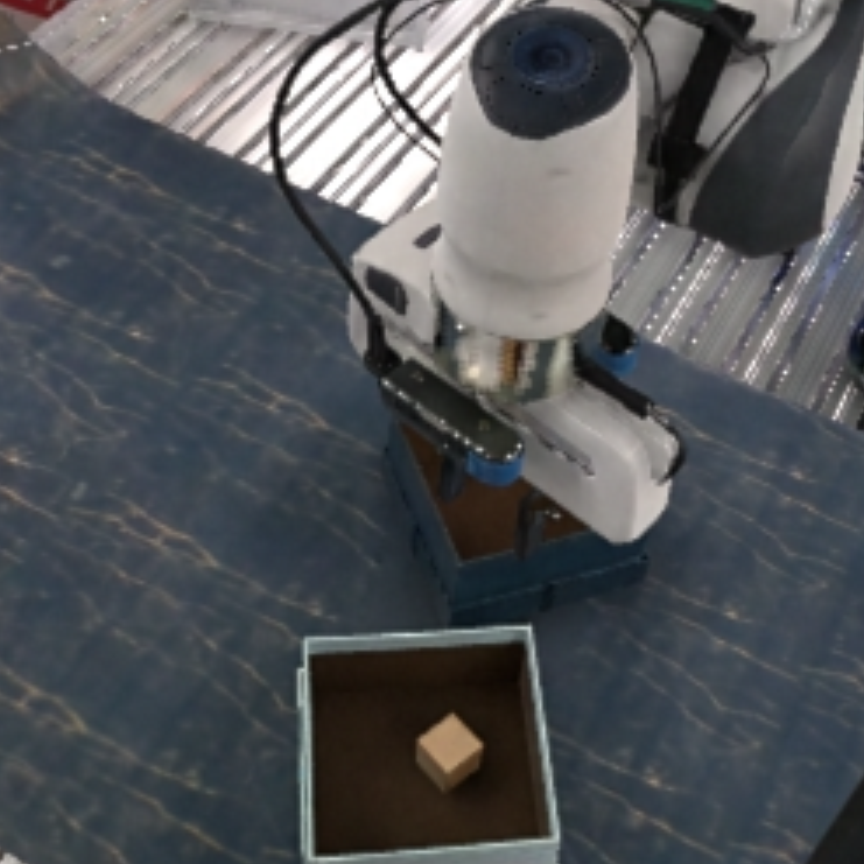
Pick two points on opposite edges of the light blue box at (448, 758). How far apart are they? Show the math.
Actual span ≈ 15.7 cm
Edge pixels: (308, 766), (548, 753)
Apparent span = √((548 − 308)² + (766 − 753)²) = 240 px
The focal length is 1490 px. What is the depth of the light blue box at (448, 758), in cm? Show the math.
Depth = focal length × actual span / apparent span = 1490 × 15.7 / 240 = 97.5 cm
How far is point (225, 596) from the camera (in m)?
1.03
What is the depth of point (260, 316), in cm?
120.9
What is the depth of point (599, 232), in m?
0.66
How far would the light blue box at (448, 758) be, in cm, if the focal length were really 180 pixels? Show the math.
Depth = focal length × actual span / apparent span = 180 × 15.7 / 240 = 11.8 cm
